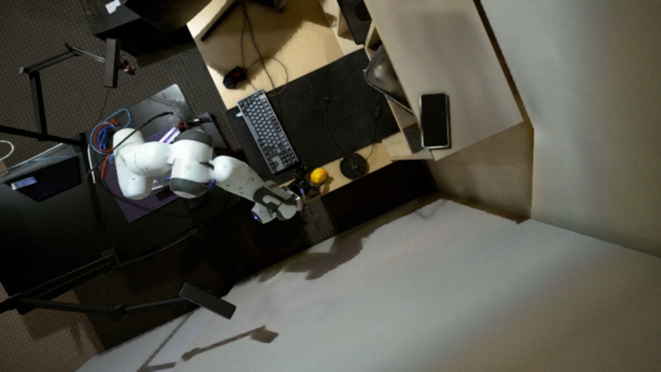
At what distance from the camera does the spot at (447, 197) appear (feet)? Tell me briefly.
Close to 7.3 feet.

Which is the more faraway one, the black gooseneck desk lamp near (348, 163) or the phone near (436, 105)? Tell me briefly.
Farther: the black gooseneck desk lamp

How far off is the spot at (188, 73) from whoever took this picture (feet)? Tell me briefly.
Roughly 8.4 feet.

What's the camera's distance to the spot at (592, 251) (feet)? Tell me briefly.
Looks like 3.2 feet.

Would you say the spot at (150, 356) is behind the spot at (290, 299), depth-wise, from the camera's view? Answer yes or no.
yes

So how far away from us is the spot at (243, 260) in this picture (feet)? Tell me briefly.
Depth: 8.6 feet.

